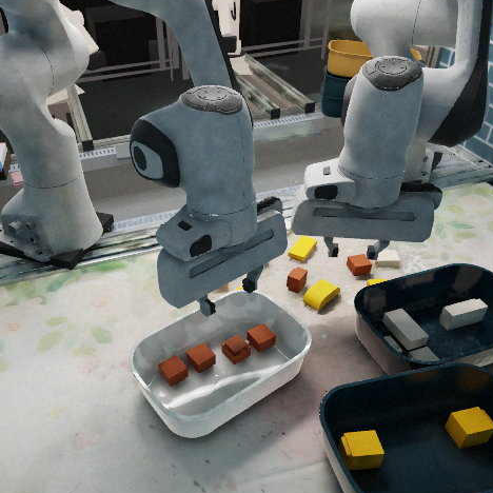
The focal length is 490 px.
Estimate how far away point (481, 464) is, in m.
0.596
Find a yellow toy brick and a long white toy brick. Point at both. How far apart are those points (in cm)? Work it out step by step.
Yellow toy brick: pixel (476, 428), depth ≈ 59.9 cm
Long white toy brick: pixel (412, 337), depth ≈ 72.8 cm
Offset across the image ≈ 9.3 cm
Depth offset = 72.8 - 59.9 = 12.9 cm
Total distance = √(offset across the image² + depth offset²) = √(9.3² + 12.9²) = 15.9 cm
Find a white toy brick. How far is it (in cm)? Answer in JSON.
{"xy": [460, 318], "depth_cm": 75.6}
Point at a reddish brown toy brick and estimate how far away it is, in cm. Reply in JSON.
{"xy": [262, 336], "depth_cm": 74.5}
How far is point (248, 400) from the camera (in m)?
0.650
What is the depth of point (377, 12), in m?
0.921
